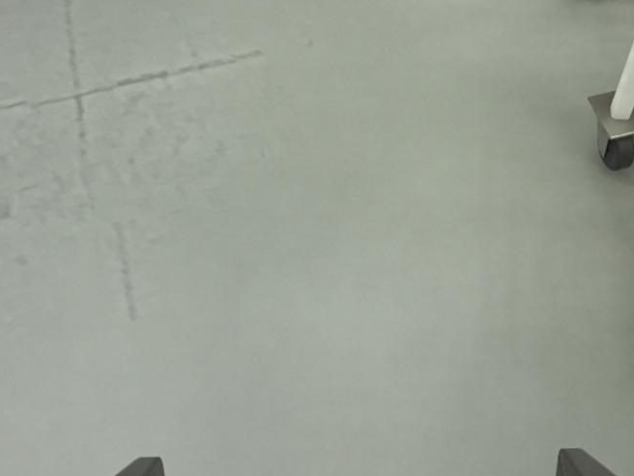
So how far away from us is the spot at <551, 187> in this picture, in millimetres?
approximately 802 millimetres
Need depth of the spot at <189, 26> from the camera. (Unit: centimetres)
approximately 93.5 centimetres
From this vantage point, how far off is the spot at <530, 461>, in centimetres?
approximately 66.6 centimetres
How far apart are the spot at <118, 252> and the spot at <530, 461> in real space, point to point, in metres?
approximately 0.397 metres
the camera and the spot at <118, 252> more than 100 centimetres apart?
no
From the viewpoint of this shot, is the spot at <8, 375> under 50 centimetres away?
no
